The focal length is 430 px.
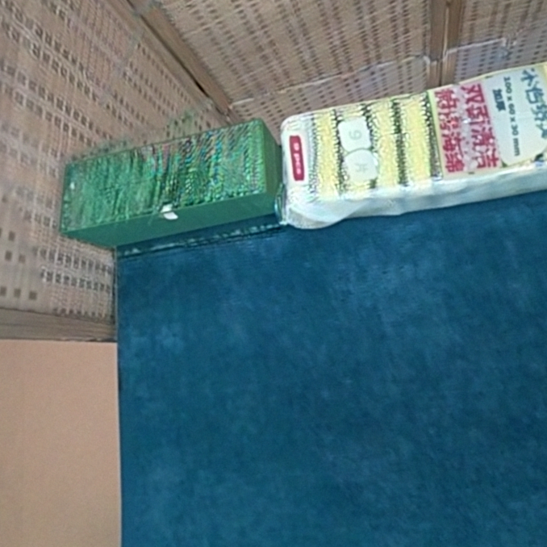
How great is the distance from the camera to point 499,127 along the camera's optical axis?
383mm

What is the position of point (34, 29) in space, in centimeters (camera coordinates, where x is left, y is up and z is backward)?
(24.0, 24.8, -46.7)

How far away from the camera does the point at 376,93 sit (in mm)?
1002

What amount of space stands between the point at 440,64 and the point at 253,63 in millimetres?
454

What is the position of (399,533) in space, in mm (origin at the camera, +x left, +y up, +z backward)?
(-126, -256, -416)

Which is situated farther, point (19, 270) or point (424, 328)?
point (19, 270)

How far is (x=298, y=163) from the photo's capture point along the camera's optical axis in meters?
0.444

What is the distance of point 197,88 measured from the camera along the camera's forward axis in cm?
82.9

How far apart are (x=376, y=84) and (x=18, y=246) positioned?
2.632 ft

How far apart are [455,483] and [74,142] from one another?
0.561 metres

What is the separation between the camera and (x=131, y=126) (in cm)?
61.5

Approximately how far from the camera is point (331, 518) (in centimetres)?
44.0

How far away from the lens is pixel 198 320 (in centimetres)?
52.9

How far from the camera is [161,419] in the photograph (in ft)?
1.716

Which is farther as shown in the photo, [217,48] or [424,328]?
[217,48]

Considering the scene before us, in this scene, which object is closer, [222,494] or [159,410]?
[222,494]

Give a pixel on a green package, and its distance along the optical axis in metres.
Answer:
(252, 204), 0.473 metres

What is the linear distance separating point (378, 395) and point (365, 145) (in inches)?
10.11
